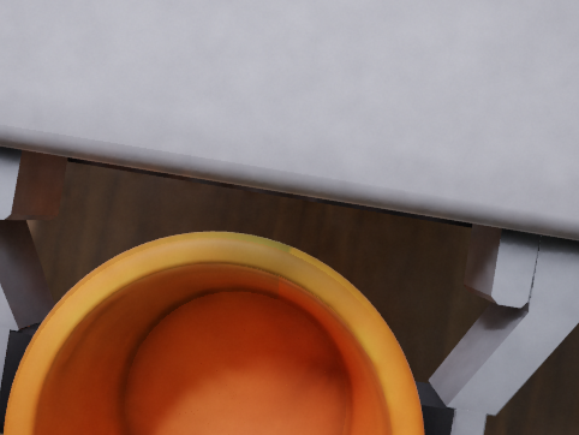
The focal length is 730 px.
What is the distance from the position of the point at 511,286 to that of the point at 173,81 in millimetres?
59

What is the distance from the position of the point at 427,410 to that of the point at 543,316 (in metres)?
0.023

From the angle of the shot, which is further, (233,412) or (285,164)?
(233,412)

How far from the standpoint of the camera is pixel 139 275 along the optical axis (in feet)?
0.343

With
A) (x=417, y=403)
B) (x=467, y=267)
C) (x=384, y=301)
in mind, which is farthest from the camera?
(x=384, y=301)

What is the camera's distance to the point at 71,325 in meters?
0.104

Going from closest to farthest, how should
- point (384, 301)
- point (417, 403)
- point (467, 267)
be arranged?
point (417, 403) < point (467, 267) < point (384, 301)

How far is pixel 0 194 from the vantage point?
11.3 centimetres

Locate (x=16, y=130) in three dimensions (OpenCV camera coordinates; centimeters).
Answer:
(-4.0, -1.3, 10.6)

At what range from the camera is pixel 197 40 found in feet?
0.342

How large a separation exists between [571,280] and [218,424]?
7.0cm

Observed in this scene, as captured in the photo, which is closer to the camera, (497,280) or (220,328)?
(497,280)

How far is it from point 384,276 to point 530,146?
0.424 feet

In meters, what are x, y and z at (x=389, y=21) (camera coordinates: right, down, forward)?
(0.014, -0.028, 0.103)

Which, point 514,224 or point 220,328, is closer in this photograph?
point 514,224

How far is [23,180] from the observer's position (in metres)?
0.115

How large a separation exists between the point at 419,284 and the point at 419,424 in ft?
0.418

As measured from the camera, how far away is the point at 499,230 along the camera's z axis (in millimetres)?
112

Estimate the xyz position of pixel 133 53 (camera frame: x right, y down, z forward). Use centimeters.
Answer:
(-2.2, -2.4, 10.4)

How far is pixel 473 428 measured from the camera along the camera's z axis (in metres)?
0.111

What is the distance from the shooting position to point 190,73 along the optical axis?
0.341ft

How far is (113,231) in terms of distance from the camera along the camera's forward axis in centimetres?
23.2

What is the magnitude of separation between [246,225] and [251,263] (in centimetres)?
12.7
